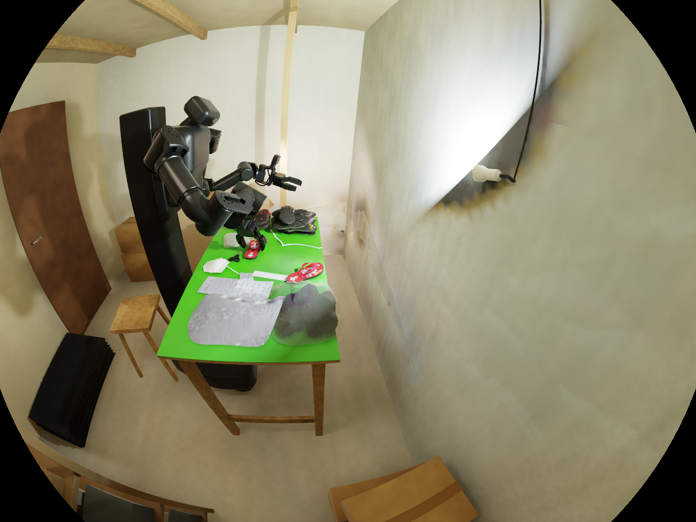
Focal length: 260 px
* **relative depth the red flip flop at (317,267) wrt the surface at (519,242):** 52 centimetres.
* **the surface at (110,387) distance from viewpoint:** 109 centimetres.
* **farther of the surface at (279,370) and the surface at (529,431):** The surface at (279,370).
* **the surface at (393,409) z distance from camera:** 138 centimetres.
* **camera depth of the surface at (352,148):** 221 centimetres.
